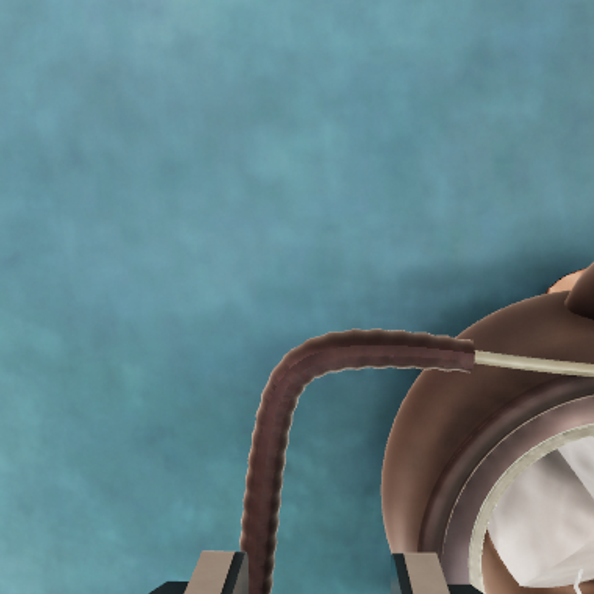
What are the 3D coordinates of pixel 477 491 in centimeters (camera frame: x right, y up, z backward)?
(3.5, -3.8, -19.2)

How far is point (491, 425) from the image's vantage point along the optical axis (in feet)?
0.607

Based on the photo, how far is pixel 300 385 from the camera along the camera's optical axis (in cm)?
17.6

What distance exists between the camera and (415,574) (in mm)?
140

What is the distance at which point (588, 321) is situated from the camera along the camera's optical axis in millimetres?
207

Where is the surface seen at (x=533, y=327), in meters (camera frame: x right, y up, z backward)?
(0.050, -0.007, -0.212)

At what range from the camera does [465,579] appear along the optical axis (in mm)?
194

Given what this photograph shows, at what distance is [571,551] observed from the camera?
212 millimetres

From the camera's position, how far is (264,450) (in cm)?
17.7

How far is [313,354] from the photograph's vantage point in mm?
175

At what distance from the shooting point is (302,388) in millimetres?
178
